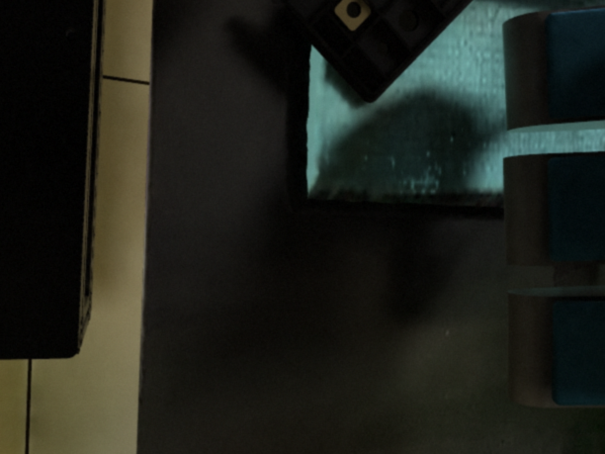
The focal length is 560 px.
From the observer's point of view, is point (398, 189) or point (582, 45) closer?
point (582, 45)

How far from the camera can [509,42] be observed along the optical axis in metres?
0.123

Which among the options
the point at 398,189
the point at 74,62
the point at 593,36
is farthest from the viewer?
the point at 74,62

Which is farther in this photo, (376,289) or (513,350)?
(376,289)

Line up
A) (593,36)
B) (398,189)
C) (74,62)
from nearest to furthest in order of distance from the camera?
1. (593,36)
2. (398,189)
3. (74,62)

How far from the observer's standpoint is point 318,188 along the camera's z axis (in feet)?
0.440

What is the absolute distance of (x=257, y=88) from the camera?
0.131 m

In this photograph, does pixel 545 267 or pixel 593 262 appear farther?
pixel 545 267

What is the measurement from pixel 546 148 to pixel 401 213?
0.147 ft

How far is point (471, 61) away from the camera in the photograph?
14.0 cm

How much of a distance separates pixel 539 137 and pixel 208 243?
9.1 centimetres

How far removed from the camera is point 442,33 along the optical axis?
137mm

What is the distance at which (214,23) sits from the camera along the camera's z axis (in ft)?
0.418

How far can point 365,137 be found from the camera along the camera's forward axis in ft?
0.443

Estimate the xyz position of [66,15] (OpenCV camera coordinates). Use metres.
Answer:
(-0.177, -0.160, 0.452)

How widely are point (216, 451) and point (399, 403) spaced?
1.95 inches

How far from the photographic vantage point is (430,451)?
156 mm

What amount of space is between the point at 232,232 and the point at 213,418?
46 mm

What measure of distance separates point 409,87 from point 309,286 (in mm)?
55

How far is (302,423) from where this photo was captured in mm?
145

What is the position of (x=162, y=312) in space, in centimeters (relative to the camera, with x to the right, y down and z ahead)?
(-3.2, 2.0, 13.2)

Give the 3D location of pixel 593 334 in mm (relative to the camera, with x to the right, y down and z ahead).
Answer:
(61, 23, 112)

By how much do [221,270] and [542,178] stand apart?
75 millimetres
